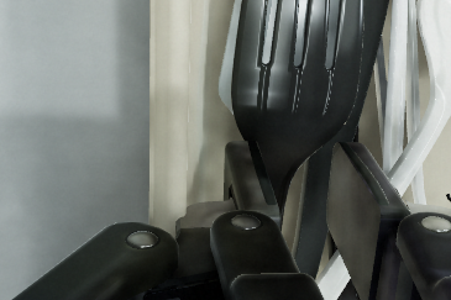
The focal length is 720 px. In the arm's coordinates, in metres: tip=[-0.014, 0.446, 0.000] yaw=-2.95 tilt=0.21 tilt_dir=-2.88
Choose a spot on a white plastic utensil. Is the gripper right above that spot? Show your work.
White plastic utensil: at (391, 104)
Going straight down, the gripper lands at: (283, 171)
Error right in the image ≈ 0.025 m
Error up in the image ≈ 0.015 m
Image right, in the arm's axes = (cos(yaw), sin(yaw)) = (cos(-2.95), sin(-2.95)) = (-0.982, -0.190)
Image up, in the arm's axes = (-sin(yaw), cos(yaw)) = (0.190, -0.982)
Move = error right * image right + error up * image up = 0.025 * (-0.982, -0.190) + 0.015 * (0.190, -0.982) = (-0.022, -0.019) m
Target = tip + move = (-0.014, 0.446) + (-0.022, -0.019) = (-0.036, 0.427) m
Length of the move = sqrt((-0.022)^2 + (-0.019)^2) = 0.029 m
Lined up (within 0.02 m)? 0.029 >= 0.02, so no
